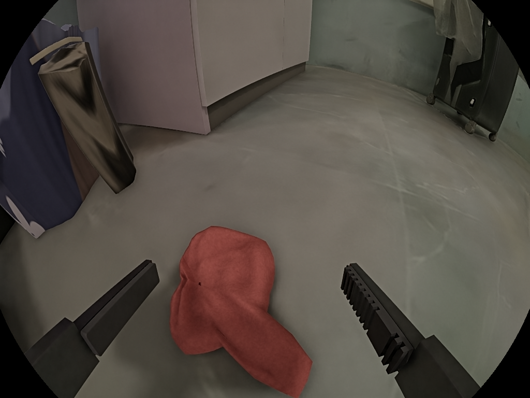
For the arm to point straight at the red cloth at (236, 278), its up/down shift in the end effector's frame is 2.1 inches down.
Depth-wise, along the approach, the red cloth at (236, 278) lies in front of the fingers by 3.2 inches.
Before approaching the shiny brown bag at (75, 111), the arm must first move 10.3 inches left and 5.7 inches up.
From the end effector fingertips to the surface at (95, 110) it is 12.6 inches.
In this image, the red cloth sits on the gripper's left.
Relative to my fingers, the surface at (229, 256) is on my left.
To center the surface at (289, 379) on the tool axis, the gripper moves 1.1 inches right and 4.3 inches down.
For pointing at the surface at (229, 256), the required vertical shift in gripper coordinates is down.
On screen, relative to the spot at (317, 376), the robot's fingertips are higher.
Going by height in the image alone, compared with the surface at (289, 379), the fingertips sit higher.
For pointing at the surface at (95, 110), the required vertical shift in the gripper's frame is up.
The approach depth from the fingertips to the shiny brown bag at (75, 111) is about 4.3 inches.
